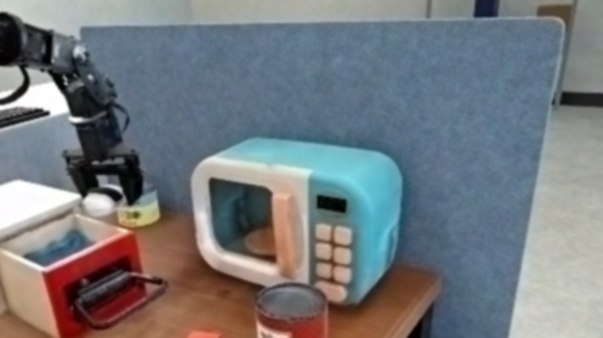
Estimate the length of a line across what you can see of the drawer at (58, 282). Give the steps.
Real size ≈ 16.5 cm
Opposite edges: (5, 303), (138, 252)
Size in pixels = √((138 - 5)² + (303 - 252)²) = 142 px
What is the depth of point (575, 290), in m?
1.771
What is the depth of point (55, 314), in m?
0.539
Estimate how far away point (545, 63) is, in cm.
49.1
